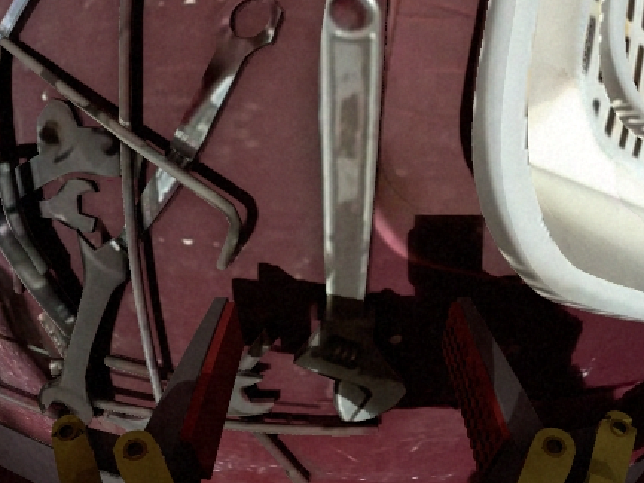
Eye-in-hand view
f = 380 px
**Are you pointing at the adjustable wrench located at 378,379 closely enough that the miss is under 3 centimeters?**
no

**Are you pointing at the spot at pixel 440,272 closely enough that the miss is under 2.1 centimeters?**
no

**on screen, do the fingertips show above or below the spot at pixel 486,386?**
In the camera image, the fingertips are above the spot at pixel 486,386.

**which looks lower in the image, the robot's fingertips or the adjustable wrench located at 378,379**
In the image, the adjustable wrench located at 378,379 appears lower than the robot's fingertips.

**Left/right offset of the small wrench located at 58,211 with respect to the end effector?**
Something like 13.3 centimeters to the left.

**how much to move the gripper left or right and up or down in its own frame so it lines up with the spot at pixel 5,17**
The gripper should go 16.1 centimeters to the left and 12.7 centimeters up.

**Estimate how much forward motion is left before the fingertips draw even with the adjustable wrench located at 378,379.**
1.2 centimeters from the fingertips.

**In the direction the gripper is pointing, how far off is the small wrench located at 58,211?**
Around 2.7 centimeters forward.

